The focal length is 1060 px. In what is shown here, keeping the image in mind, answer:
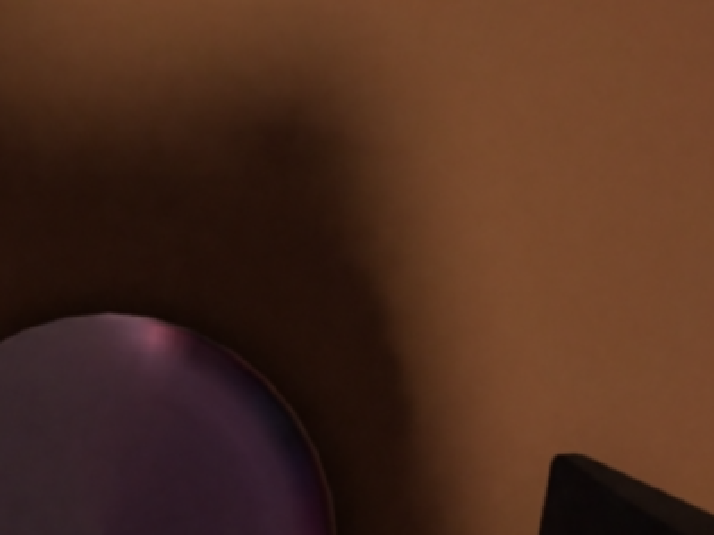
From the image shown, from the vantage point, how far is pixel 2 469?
119mm

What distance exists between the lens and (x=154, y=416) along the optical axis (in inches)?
4.88

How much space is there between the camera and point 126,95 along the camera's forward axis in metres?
0.149

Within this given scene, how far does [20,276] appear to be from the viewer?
140mm

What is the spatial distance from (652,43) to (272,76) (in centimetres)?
5.5

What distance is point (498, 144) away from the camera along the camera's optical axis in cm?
15.5

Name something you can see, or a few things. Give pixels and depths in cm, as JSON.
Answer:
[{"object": "small round disc", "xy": [67, 512], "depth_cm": 11.9}]

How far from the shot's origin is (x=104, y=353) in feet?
0.411

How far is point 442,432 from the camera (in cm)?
14.3

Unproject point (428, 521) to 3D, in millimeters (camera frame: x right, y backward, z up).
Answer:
(9, -139, -32)

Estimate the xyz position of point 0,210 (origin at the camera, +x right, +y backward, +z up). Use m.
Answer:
(-0.050, -0.142, 0.008)

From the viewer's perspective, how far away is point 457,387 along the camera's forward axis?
0.145 metres
